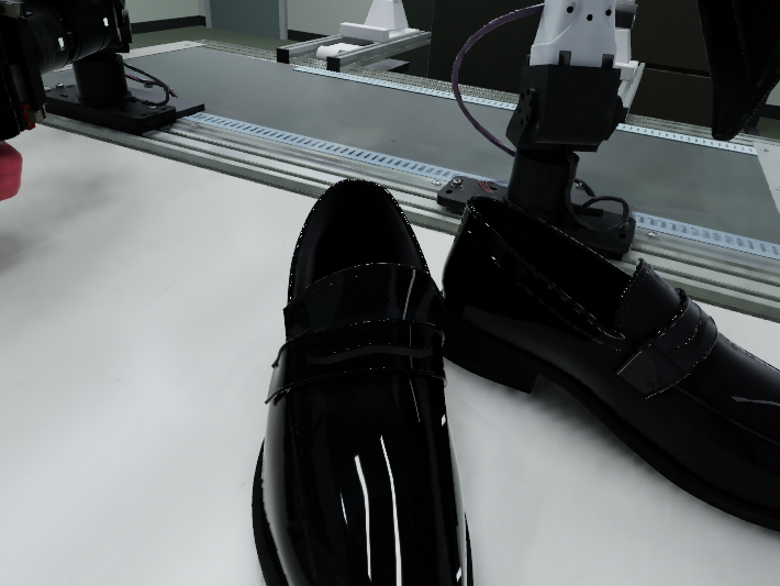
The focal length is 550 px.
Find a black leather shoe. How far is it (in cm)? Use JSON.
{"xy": [557, 313], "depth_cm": 32.1}
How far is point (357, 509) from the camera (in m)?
0.22
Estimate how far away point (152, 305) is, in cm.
41.6
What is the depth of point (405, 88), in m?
1.04
